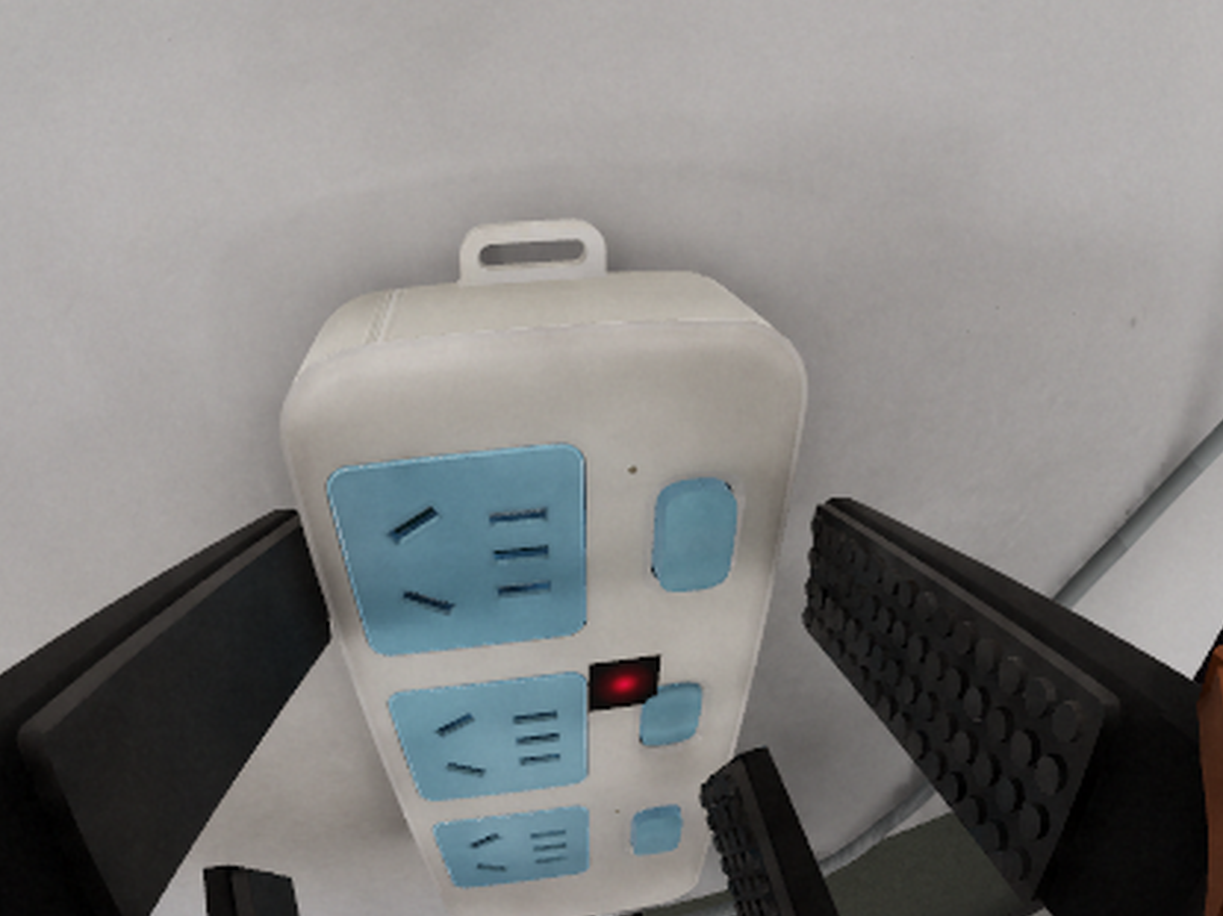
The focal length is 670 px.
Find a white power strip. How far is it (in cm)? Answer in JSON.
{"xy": [523, 708], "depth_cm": 11.3}
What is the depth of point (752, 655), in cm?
11.7
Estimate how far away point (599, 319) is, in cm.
7.8
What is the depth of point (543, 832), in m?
0.139
